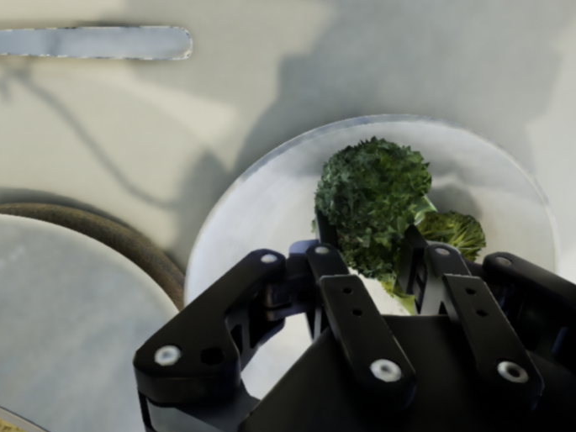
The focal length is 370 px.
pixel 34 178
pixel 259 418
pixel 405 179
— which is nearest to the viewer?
pixel 259 418

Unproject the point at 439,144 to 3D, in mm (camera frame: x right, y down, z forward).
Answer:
(70, -33, 170)

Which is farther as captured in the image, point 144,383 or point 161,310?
point 161,310

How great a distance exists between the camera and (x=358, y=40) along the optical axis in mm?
180

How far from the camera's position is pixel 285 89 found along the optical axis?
0.187 m

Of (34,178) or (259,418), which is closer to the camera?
(259,418)

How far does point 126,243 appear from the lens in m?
0.204

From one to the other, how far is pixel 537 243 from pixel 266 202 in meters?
0.135

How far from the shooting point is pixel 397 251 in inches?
5.86

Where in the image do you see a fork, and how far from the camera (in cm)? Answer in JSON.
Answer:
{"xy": [155, 38], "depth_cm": 17.3}

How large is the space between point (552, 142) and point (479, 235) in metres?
0.080

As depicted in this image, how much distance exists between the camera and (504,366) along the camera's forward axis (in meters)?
0.075

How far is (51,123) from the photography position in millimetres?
189

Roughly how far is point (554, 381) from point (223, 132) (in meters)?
0.168

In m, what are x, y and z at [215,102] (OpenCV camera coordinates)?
(-0.037, -0.058, 0.188)

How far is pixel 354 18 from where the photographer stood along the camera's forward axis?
0.578 ft

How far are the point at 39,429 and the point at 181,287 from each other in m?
0.115

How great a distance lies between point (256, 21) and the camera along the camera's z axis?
0.574ft
